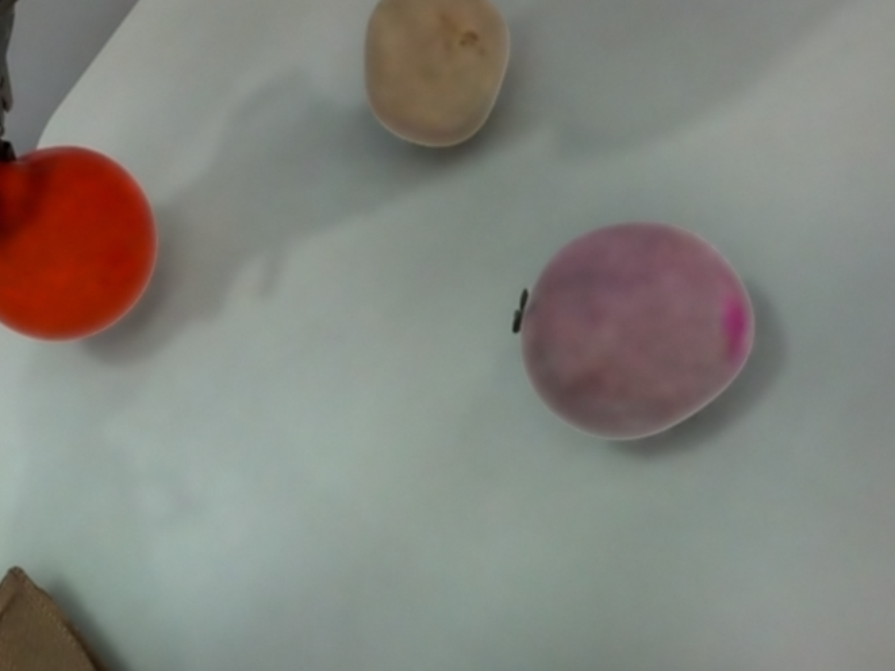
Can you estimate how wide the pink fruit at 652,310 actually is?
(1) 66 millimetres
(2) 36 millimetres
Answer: (1) 66 millimetres
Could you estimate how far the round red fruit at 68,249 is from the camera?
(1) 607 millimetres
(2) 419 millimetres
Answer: (2) 419 millimetres
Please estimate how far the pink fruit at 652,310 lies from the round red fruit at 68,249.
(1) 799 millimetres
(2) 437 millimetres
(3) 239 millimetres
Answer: (3) 239 millimetres
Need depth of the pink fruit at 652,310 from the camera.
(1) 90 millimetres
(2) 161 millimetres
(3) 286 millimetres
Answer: (3) 286 millimetres
